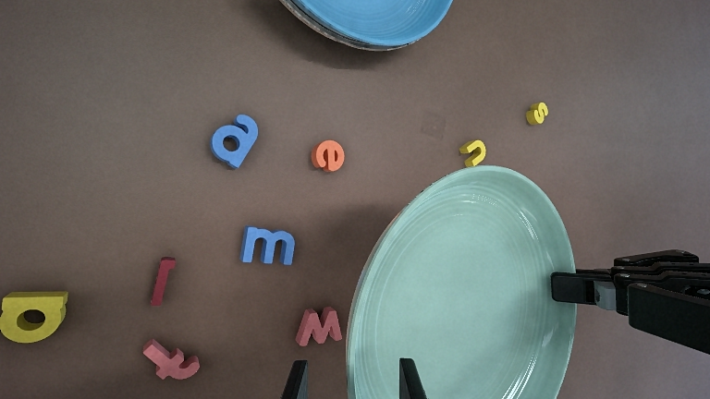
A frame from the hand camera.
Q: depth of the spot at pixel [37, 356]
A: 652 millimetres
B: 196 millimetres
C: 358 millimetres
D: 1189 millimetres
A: B
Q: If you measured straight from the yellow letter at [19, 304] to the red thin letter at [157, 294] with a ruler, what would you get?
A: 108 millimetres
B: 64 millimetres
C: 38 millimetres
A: B
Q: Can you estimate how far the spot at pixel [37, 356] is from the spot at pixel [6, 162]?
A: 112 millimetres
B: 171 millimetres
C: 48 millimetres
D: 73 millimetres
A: A
